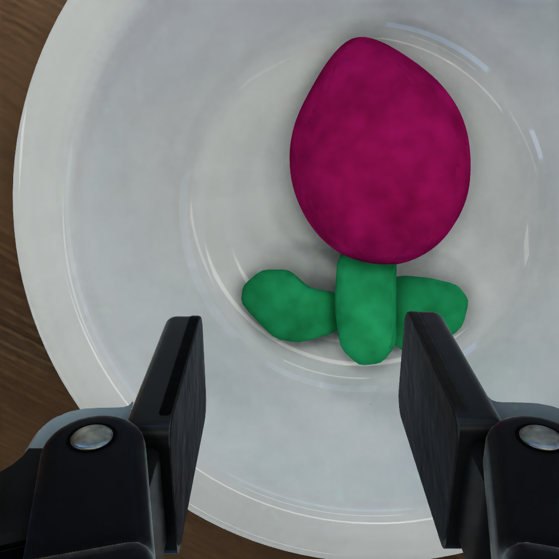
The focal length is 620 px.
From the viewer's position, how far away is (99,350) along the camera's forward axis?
0.595ft

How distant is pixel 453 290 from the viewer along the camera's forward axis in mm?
229

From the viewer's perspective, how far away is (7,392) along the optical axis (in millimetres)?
254

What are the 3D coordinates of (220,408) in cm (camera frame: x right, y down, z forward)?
(-2.0, 4.3, 20.8)

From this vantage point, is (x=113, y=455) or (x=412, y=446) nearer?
(x=113, y=455)

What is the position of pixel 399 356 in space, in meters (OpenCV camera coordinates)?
(0.046, 0.030, 0.241)

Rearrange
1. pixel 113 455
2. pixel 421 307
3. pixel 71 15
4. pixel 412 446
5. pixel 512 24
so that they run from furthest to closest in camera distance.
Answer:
1. pixel 421 307
2. pixel 512 24
3. pixel 71 15
4. pixel 412 446
5. pixel 113 455

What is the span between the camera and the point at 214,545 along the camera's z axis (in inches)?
10.23

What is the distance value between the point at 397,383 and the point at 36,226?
14.0 centimetres

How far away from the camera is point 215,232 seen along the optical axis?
9.34 inches

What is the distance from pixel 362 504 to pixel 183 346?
11.2cm

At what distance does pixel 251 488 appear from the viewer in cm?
18.6

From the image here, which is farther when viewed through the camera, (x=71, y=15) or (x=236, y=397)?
(x=236, y=397)

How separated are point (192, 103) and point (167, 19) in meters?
0.040

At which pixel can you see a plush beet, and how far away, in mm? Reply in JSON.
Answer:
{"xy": [388, 208], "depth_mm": 195}

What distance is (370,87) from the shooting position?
0.640ft

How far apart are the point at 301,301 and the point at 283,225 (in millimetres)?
32

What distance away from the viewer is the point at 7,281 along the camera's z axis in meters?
0.248
